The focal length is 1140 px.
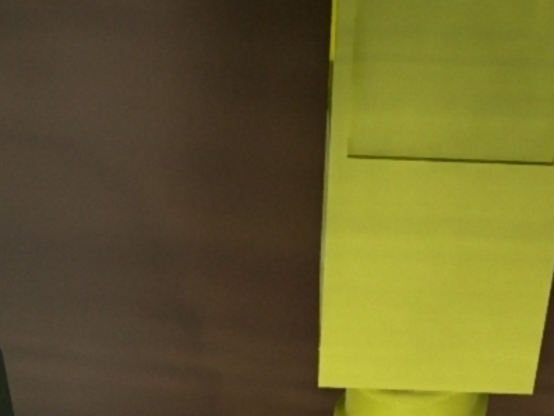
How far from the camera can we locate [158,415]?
0.204 metres

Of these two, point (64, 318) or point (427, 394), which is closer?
point (427, 394)

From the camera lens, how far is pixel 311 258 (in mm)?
184

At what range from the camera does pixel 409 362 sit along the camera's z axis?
15.6cm

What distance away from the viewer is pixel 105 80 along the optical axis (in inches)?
6.62

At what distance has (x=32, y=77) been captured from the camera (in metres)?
0.168

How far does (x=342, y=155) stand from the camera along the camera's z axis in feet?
0.456

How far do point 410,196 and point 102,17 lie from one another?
53 millimetres

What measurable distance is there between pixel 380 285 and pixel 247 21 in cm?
4.3

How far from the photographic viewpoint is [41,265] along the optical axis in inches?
7.36

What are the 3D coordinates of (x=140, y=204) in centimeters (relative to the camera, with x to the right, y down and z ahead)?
(-2.1, -0.1, 18.0)

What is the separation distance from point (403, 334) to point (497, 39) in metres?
0.044

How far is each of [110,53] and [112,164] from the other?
0.019 metres

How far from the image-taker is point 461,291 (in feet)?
0.490

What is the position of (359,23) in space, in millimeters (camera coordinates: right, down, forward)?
(9, -21, 130)

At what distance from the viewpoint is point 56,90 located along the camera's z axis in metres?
0.169

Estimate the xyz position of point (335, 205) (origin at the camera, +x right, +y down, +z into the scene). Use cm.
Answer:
(0.7, 0.0, 14.3)

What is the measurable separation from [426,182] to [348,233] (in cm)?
1.2
